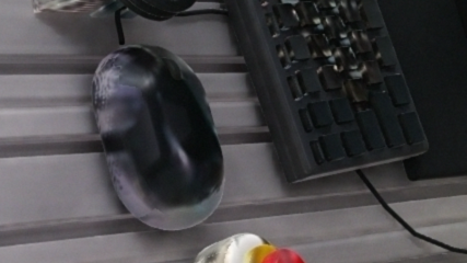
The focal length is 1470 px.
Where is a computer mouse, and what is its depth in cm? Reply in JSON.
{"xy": [178, 191], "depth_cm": 68.1}
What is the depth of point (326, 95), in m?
0.79
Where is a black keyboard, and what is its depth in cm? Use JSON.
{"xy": [336, 99], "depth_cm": 78.8}
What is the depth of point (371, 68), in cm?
81.7
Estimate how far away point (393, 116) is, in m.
0.82
